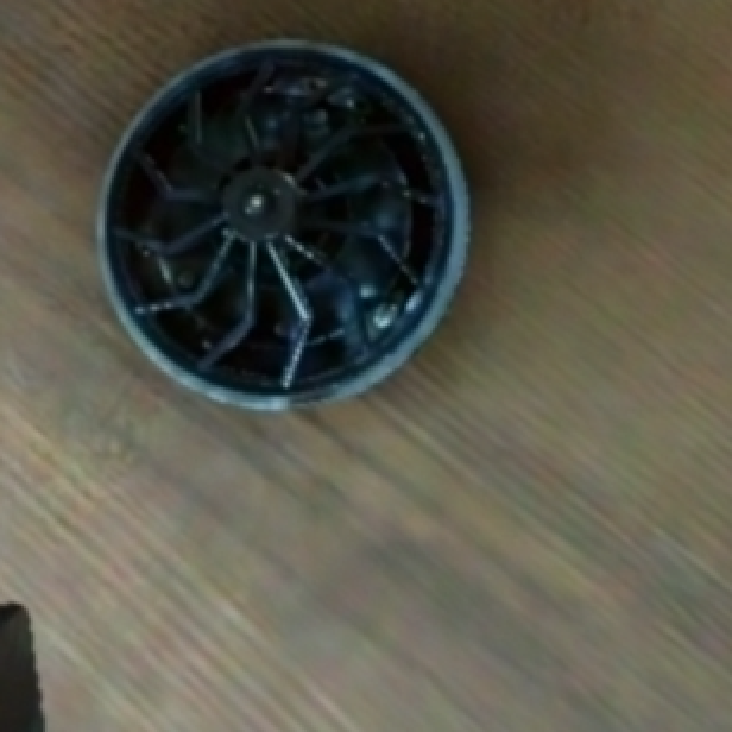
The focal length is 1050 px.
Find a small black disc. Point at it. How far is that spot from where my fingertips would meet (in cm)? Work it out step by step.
Where the fingertips would meet: at (486, 675), depth ≈ 9.1 cm
Small black disc: at (279, 245), depth ≈ 13.5 cm
Ahead = object depth - fingertip depth = 13.5 - 9.1 = 4.4 cm
Right of the fingertips ≈ -2.5 cm
Down from the fingertips ≈ -3.6 cm
Total distance = √(ahead² + right² + down²) = √(4.4² + (-2.5)² + (-3.6)²) = 6.2 cm
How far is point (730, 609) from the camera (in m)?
0.157
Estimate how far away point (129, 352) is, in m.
0.167
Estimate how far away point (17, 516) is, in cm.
16.4
